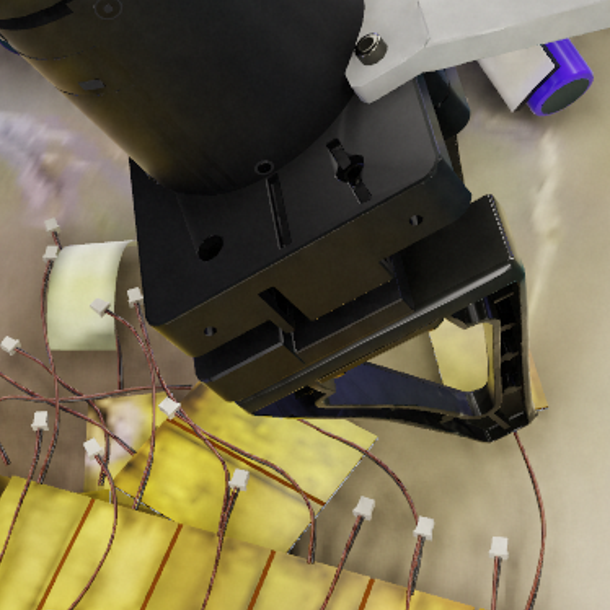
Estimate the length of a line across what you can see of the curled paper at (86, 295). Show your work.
Real size ≈ 3.1 cm
Endpoints: (75, 350), (97, 243)
Apparent size = √((97 - 75)² + (350 - 243)²) = 109 px
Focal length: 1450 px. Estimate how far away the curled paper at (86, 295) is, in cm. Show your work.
Distance from the camera = focal length · real size / apparent size = 1450 · 3.1 / 109 = 41.2 cm
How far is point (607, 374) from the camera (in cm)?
34.9
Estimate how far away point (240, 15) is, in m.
0.252
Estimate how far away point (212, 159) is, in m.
0.272
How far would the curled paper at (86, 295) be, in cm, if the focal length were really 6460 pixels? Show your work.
Distance from the camera = focal length · real size / apparent size = 6460 · 3.1 / 109 = 183.7 cm
